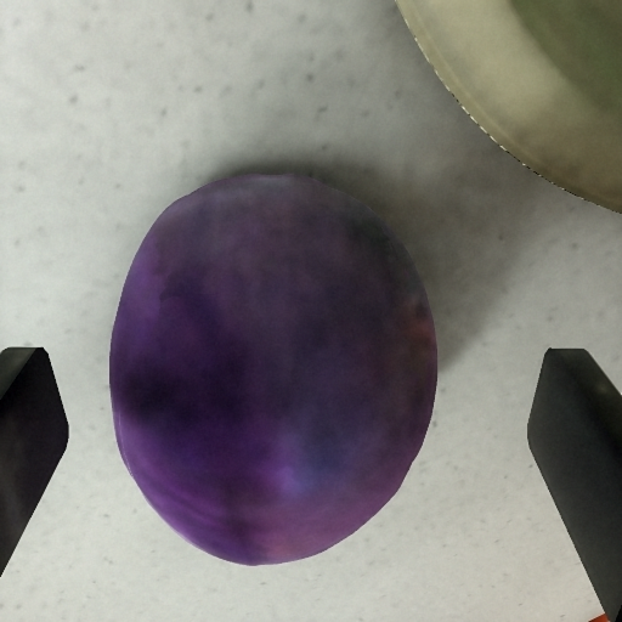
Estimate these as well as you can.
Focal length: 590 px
Query: What depth does the camera see the purple plum at (329,413) at?
Result: It's roughly 3.8 inches from the lens.
Query: Quick one: pixel (107,117) or pixel (558,616), which is farther out from the camera?
Result: Probably pixel (558,616).
Query: distance from camera to pixel (301,9)?
Result: It's roughly 4.6 inches from the lens.
